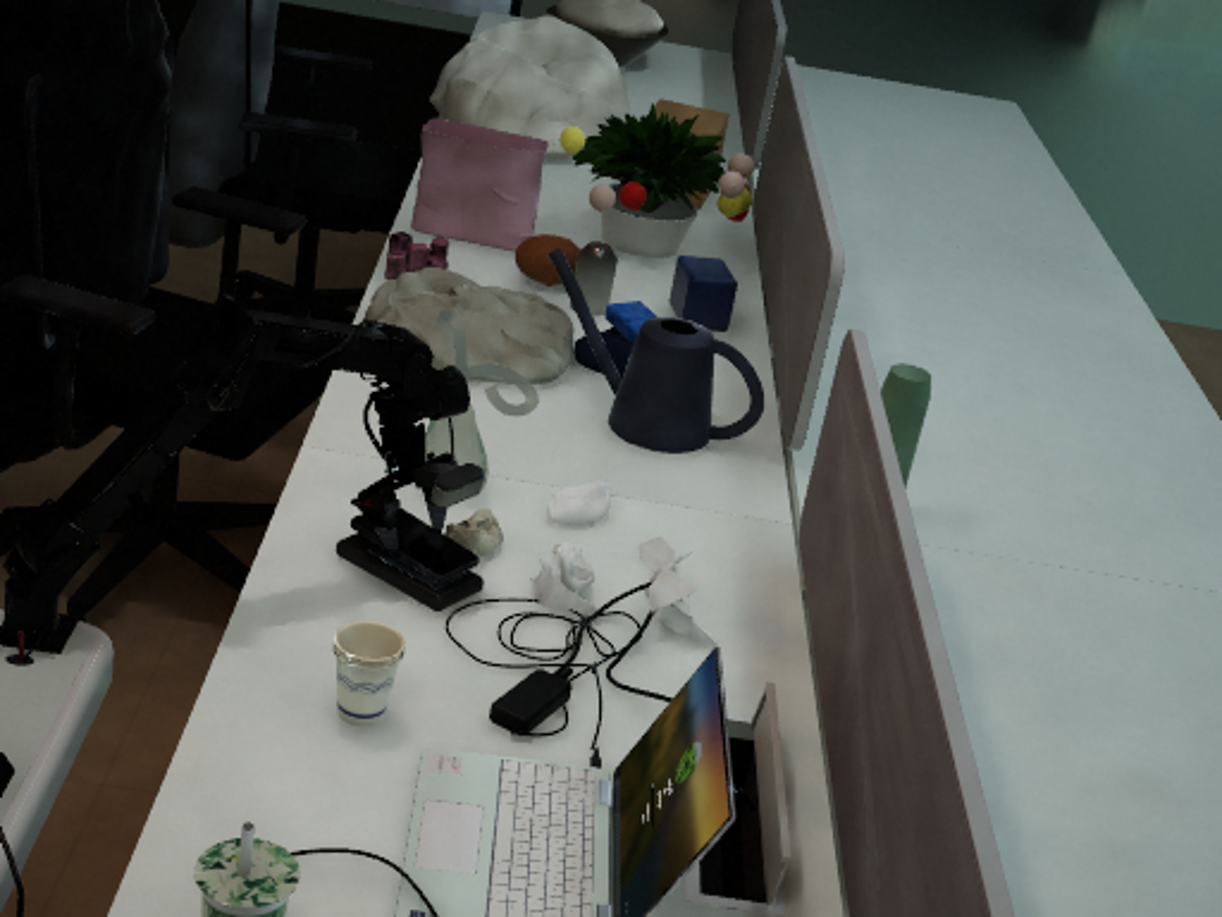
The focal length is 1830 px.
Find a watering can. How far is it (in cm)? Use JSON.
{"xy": [662, 349], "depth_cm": 274.8}
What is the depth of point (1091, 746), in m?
2.256
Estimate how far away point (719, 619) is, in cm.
238.1
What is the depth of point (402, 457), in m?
2.278
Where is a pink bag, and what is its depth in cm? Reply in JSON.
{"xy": [490, 197], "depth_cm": 342.7}
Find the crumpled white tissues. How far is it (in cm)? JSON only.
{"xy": [657, 555], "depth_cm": 248.1}
